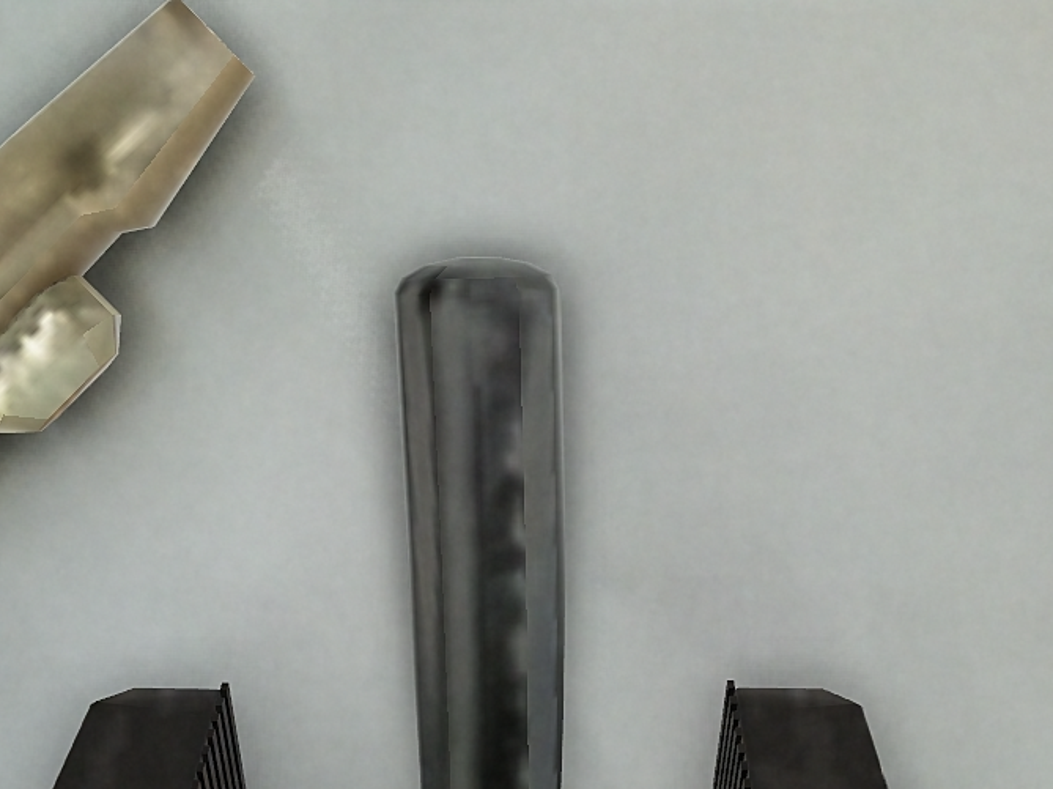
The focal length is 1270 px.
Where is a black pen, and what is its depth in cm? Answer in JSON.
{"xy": [491, 325], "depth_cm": 9.6}
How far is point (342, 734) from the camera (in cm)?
10.6
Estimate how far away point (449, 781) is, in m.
0.10
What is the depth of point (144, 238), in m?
0.10
